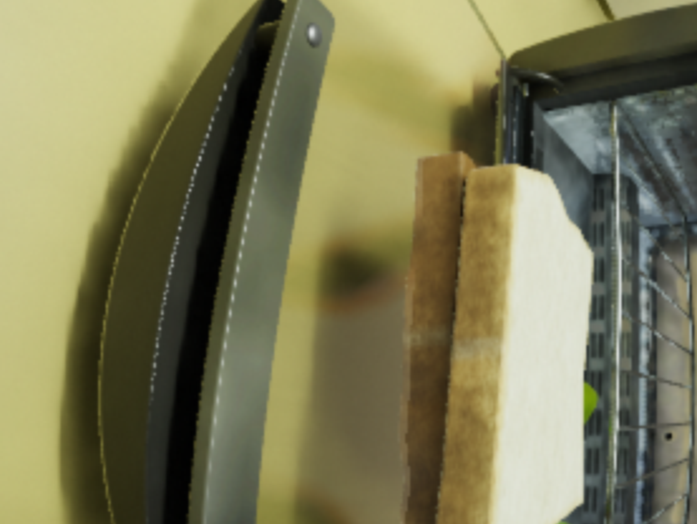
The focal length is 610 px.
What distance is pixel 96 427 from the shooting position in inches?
5.88

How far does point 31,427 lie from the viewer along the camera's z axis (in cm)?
13.5

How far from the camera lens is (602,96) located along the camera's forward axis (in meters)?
0.274

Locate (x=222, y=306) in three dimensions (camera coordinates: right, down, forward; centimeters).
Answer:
(-2.4, 0.9, 11.6)

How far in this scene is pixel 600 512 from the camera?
30.4cm

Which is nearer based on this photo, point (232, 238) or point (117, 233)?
point (232, 238)

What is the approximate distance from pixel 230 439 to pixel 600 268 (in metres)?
0.285

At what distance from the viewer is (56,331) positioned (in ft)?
0.469

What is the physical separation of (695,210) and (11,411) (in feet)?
1.404

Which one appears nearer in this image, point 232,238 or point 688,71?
point 232,238

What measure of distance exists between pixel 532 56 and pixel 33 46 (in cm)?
23.8

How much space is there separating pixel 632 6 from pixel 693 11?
34.7 cm

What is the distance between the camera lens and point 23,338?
0.136 m

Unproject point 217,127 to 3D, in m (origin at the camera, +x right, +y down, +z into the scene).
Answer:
(-0.030, -0.029, 0.131)

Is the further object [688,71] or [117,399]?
[688,71]

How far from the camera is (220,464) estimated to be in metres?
0.111

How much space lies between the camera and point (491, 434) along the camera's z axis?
0.151 meters
